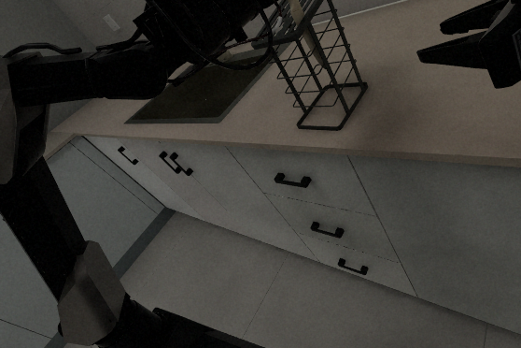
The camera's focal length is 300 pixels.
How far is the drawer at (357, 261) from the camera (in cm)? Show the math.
True span: about 37.1 cm
Edge pixels: (303, 241), (409, 280)
Span in pixels = sqrt((409 - 303)^2 + (280 - 241)^2) = 113 px
Distance from the camera = focal length * true span / span in pixels = 300 * 37.1 / 113 = 98.5 cm
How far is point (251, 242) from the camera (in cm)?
156.4
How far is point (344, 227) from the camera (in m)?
0.818
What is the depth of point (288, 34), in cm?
46.8
